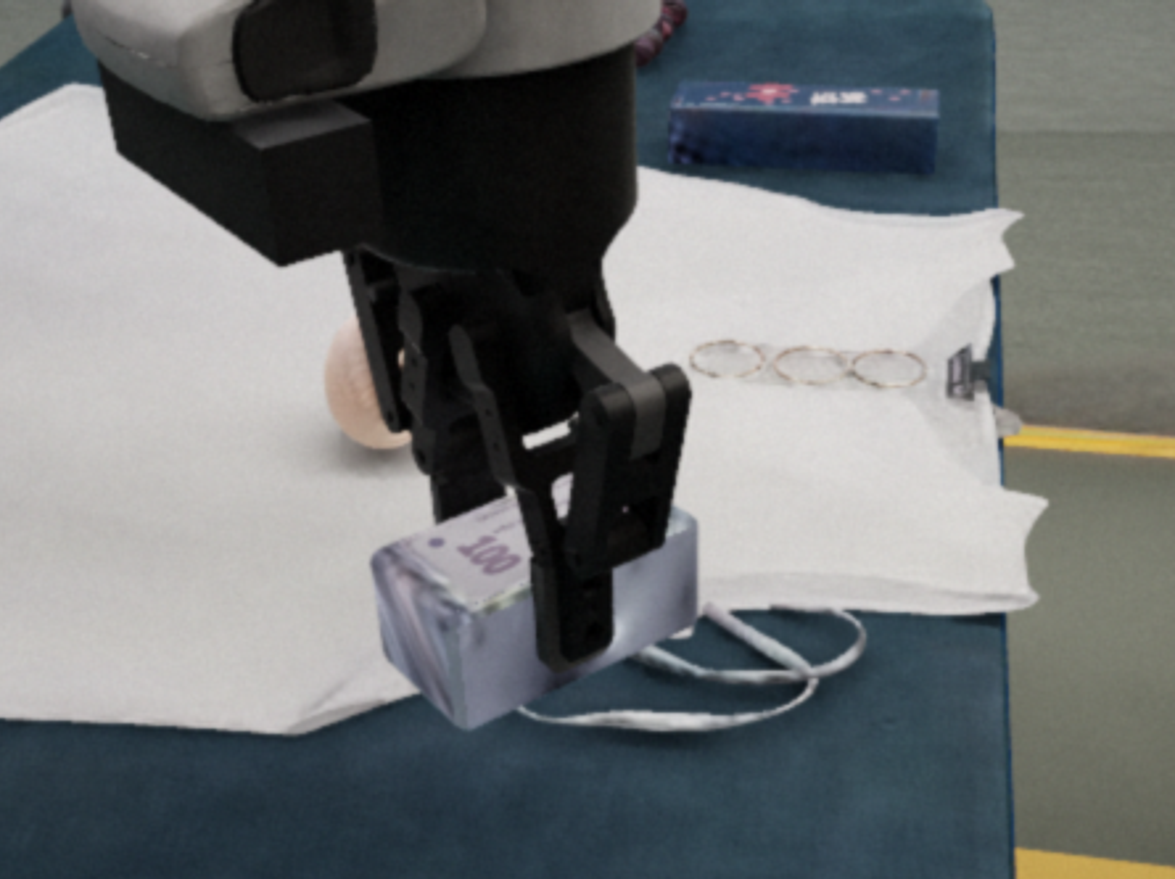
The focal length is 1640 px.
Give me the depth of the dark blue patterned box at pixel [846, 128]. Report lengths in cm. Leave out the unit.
95.4
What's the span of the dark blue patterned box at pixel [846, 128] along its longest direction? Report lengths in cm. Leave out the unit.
15.7
